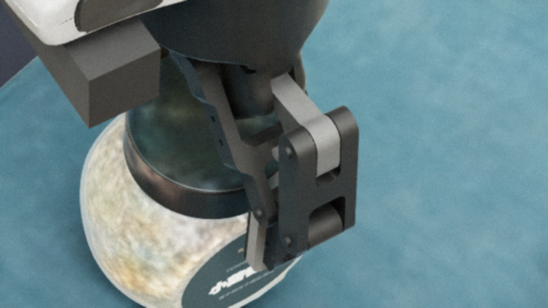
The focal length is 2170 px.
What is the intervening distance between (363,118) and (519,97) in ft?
0.232

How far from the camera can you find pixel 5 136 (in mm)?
921

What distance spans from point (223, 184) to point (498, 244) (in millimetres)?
163

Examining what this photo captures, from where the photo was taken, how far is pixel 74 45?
65.5 cm

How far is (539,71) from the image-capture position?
3.157 feet

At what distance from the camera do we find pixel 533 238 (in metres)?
0.918

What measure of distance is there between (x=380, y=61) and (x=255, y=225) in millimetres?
200

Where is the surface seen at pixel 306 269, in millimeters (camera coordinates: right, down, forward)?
(14, 48, 901)

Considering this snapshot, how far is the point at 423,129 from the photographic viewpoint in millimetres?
941

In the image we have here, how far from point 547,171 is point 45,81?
0.720 feet

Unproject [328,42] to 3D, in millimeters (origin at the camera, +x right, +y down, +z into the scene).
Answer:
(24, -49, 961)

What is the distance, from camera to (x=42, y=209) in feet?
2.969

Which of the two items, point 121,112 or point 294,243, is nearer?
point 121,112

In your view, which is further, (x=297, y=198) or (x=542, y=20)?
(x=542, y=20)

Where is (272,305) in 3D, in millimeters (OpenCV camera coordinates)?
(-1, 62, 891)

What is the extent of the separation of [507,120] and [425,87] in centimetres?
3.8

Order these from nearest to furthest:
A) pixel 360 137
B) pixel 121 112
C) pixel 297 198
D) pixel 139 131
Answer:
pixel 121 112, pixel 297 198, pixel 139 131, pixel 360 137

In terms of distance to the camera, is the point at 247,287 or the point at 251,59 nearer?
the point at 251,59

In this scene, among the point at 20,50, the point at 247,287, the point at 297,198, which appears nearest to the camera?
the point at 297,198

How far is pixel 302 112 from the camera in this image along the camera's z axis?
0.721m

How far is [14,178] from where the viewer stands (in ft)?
2.990

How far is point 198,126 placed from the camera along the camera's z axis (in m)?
0.813

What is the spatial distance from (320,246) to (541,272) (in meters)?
0.093
